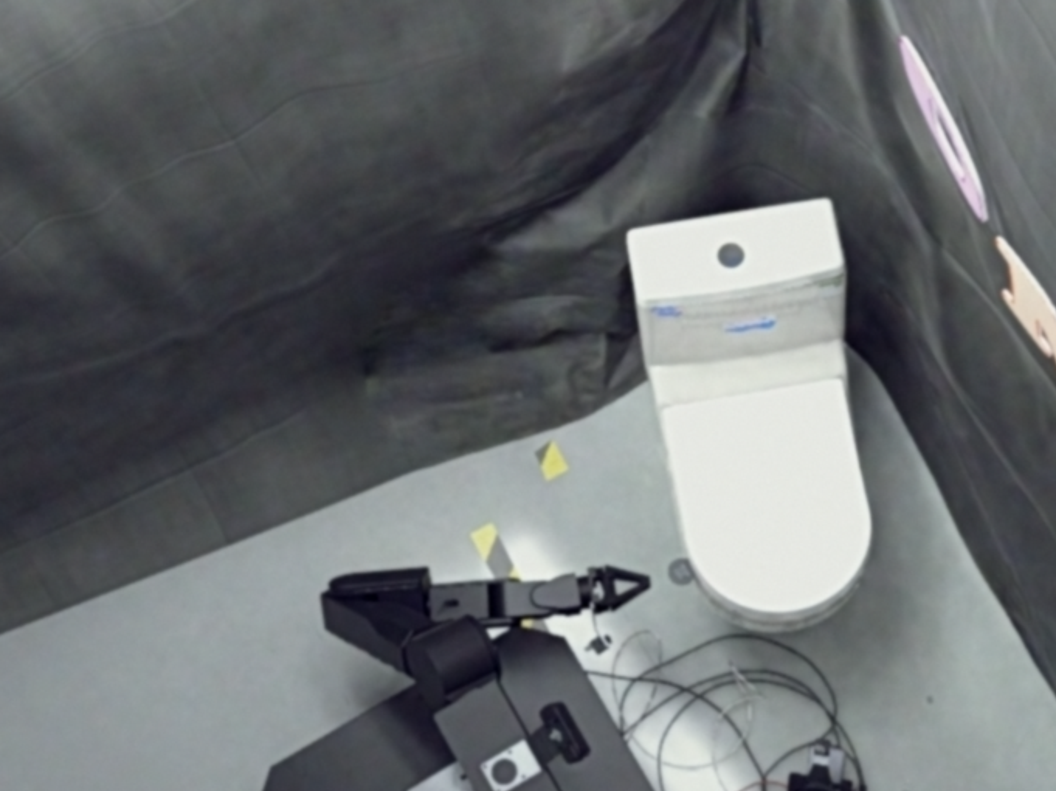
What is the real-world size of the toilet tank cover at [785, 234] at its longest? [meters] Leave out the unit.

0.34

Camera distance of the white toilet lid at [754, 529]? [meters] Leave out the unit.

3.88

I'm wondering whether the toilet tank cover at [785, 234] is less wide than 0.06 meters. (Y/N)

N.

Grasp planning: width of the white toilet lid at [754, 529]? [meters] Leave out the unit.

0.31

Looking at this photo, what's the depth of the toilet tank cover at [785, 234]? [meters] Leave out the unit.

3.79

